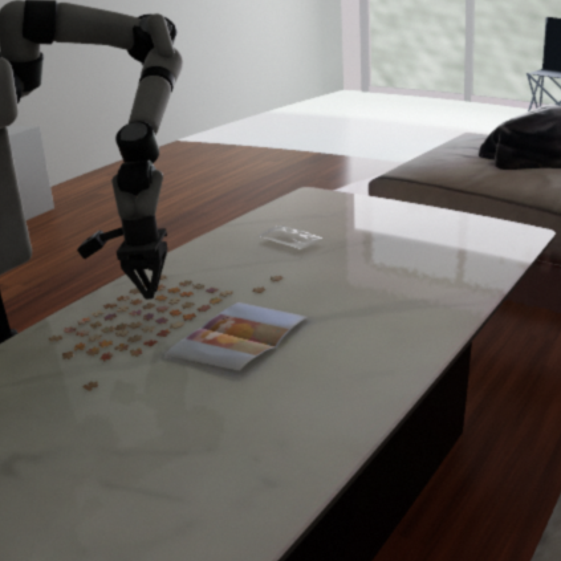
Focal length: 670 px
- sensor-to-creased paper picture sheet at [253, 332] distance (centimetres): 108.5
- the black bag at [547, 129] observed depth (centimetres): 205.6
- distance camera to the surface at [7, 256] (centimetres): 124.2
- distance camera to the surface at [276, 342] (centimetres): 105.1
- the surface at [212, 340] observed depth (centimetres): 106.9
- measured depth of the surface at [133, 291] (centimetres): 127.9
